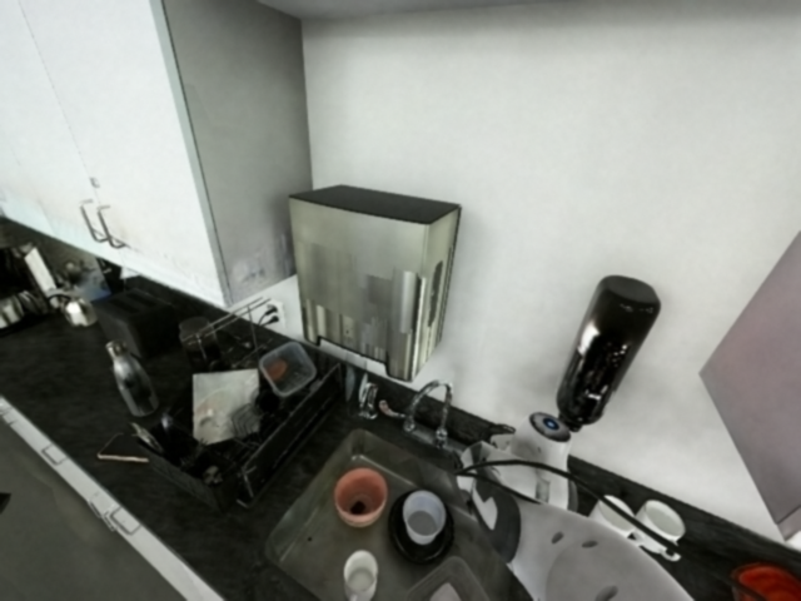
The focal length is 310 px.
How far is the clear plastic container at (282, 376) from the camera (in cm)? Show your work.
Actual size ~ 14.6 cm
Opposite edges: (268, 380), (307, 355)
Apparent size = sqrt((307 - 268)**2 + (380 - 355)**2) = 46 px
Distance from the camera = focal length * actual size / apparent size = 310 * 14.6 / 46 = 98.4 cm
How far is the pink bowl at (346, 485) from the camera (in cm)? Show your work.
Actual size ~ 15.0 cm
Opposite edges: (361, 468), (361, 522)
Apparent size = 522 - 468 = 54 px
Distance from the camera = focal length * actual size / apparent size = 310 * 15.0 / 54 = 86.1 cm
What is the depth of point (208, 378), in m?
0.853
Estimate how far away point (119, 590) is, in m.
1.262
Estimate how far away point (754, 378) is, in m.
0.482
